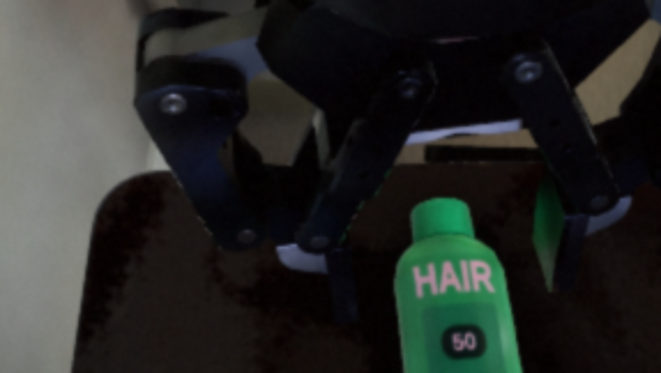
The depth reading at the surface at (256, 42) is 19.2 centimetres.
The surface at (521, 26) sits 15.6 centimetres from the camera.
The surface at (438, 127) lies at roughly 20.9 centimetres from the camera.
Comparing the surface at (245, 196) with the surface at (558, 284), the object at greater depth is the surface at (558, 284).
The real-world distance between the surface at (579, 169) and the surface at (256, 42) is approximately 8.5 centimetres.
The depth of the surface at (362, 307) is 34.0 centimetres.
